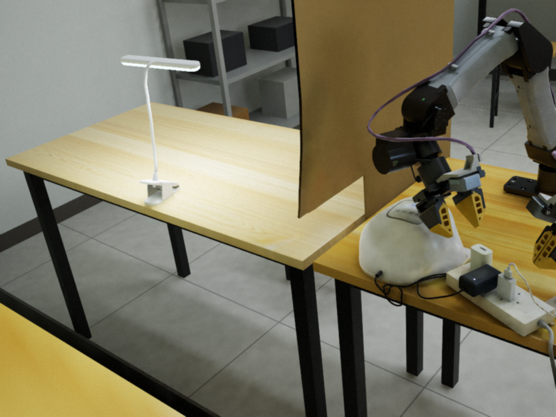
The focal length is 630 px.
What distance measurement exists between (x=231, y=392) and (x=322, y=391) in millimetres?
564

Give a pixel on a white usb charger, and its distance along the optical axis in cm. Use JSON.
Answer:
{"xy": [508, 288], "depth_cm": 106.9}

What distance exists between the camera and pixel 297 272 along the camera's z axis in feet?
4.532

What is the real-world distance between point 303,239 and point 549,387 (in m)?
1.053

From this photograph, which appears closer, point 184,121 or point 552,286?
point 552,286

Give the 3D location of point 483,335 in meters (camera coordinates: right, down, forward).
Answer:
(0.704, 0.436, 2.155)

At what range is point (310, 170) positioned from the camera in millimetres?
1218

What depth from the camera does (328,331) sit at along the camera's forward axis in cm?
226.1

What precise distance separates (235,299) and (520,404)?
1.107 metres

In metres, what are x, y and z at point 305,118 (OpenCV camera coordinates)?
(0.050, -0.164, 1.143)

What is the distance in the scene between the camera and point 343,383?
146.9cm

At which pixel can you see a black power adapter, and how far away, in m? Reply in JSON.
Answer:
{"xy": [486, 276], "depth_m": 1.096}

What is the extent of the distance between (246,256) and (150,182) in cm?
123.3

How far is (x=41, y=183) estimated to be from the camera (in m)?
2.064

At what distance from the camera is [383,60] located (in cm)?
135.0

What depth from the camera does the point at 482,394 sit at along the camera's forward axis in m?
1.923

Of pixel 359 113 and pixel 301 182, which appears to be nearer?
pixel 301 182

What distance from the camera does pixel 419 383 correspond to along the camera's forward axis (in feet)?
6.535

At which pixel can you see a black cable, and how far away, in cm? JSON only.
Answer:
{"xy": [421, 279], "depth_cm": 119.2}

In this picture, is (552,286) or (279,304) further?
(279,304)
